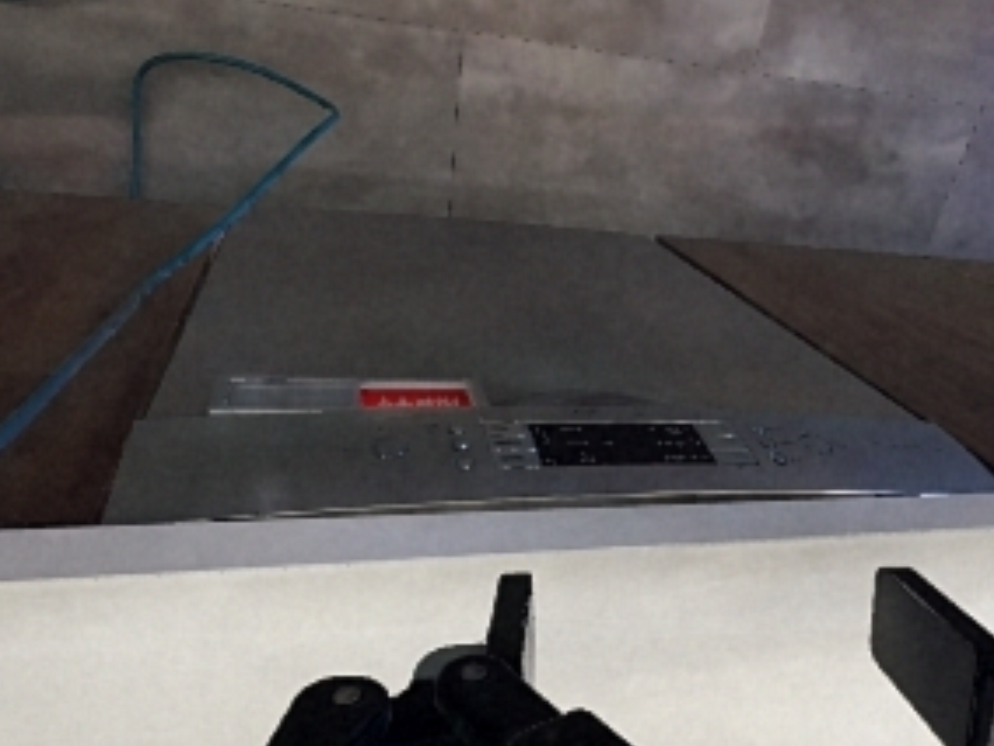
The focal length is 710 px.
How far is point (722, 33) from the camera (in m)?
1.078
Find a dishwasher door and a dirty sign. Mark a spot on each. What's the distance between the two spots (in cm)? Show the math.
Dishwasher door: at (652, 418), depth ≈ 49.2 cm
Dirty sign: at (264, 394), depth ≈ 46.3 cm
Gap across the image ≈ 25.7 cm
Depth gap = 49.2 - 46.3 = 2.9 cm
Distance = sqrt(gap across the image^2 + depth gap^2) = sqrt(25.7^2 + 2.9^2) = 25.9 cm
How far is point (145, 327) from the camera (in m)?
0.587
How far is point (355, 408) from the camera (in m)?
0.456
